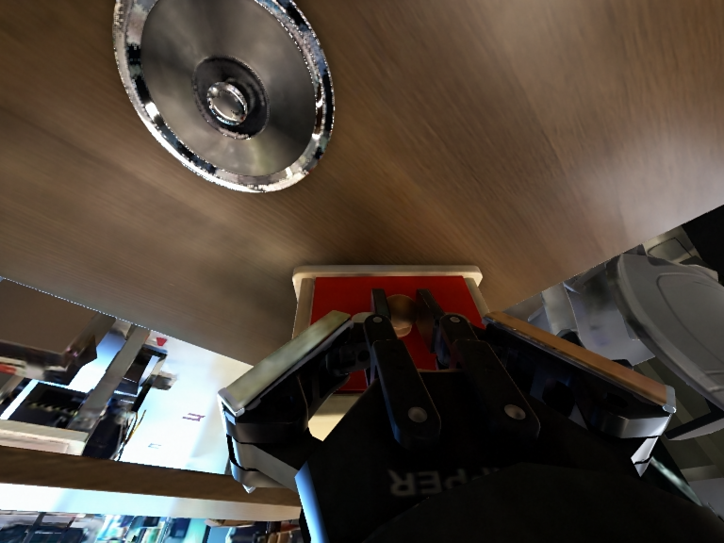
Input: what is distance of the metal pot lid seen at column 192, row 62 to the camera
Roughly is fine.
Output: 0.12 meters
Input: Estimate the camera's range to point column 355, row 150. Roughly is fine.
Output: 0.16 meters
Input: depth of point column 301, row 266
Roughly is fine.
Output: 0.21 meters
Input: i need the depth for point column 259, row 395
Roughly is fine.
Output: 0.08 meters
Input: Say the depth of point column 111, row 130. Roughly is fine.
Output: 0.15 meters
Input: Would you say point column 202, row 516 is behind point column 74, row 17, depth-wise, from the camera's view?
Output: yep
